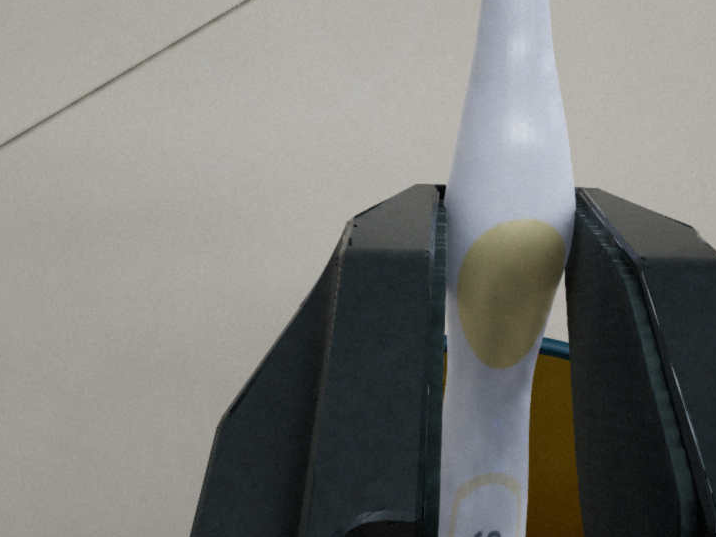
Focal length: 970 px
The distance between the camera and pixel (x=676, y=440) comes out to 0.062 m.
Looking at pixel (x=589, y=485) and pixel (x=266, y=319), the one further back is pixel (x=266, y=319).
In camera coordinates, pixel (x=626, y=15) has a depth of 0.313 m.
The range from the camera to pixel (x=594, y=170) is 0.278 m.
The camera sees pixel (x=9, y=34) at a depth of 0.299 m.
Pixel (x=574, y=70) has a depth from the camera of 0.299 m.
The Euclidean distance from pixel (x=594, y=170) to pixel (x=589, y=485) measures 0.204 m.
